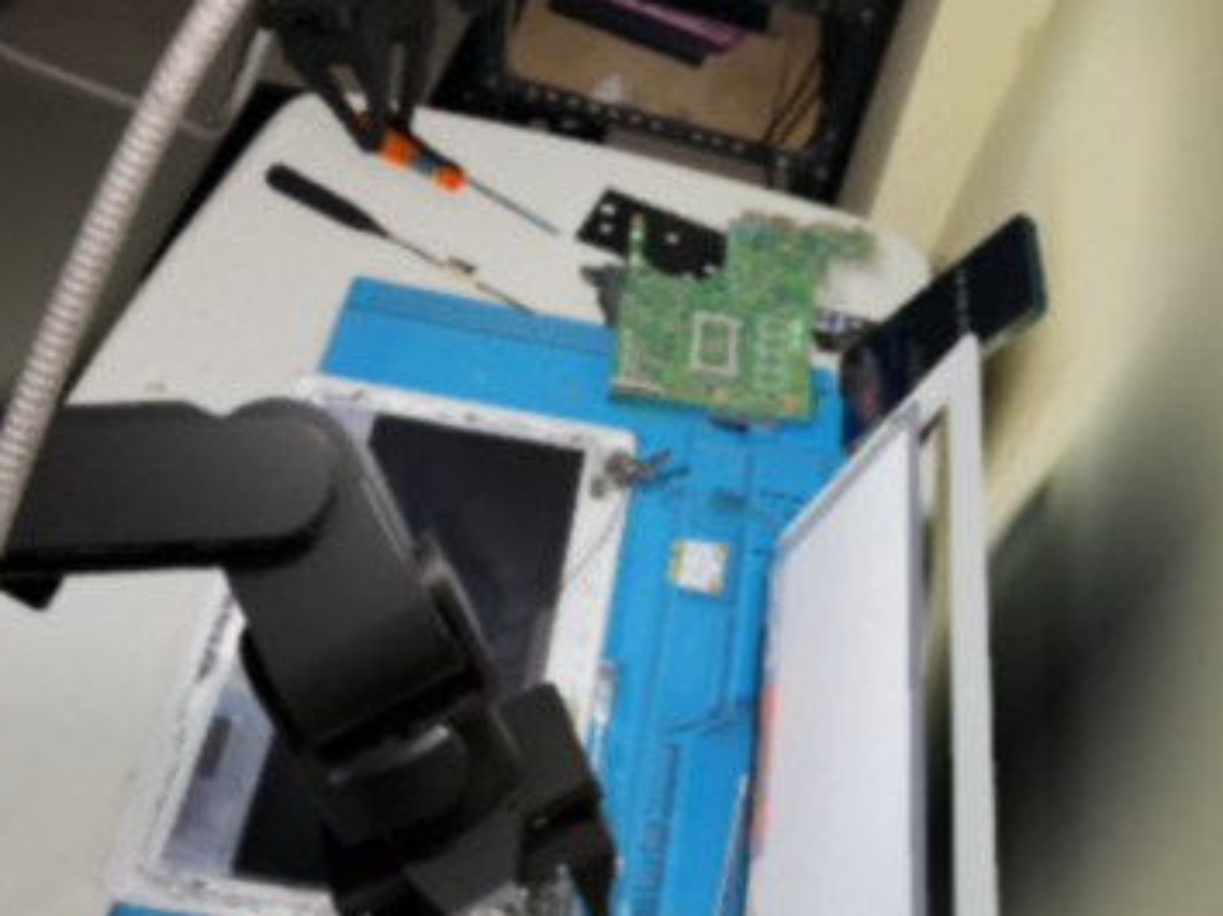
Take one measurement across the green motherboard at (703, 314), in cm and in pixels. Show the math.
Physical size ≈ 11.7 cm
Opposite edges: (619, 302), (811, 330)
Size in pixels = √((811 − 619)² + (330 − 302)²) = 194 px
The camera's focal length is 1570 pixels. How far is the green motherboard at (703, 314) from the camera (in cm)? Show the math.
Distance from the camera = focal length × physical size / size in pixels = 1570 × 11.7 / 194 = 94.7 cm
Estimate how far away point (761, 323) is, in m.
0.95
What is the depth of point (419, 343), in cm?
92.3
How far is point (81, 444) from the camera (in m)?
0.52
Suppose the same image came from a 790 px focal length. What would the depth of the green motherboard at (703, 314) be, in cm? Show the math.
Distance from the camera = focal length × physical size / size in pixels = 790 × 11.7 / 194 = 47.6 cm
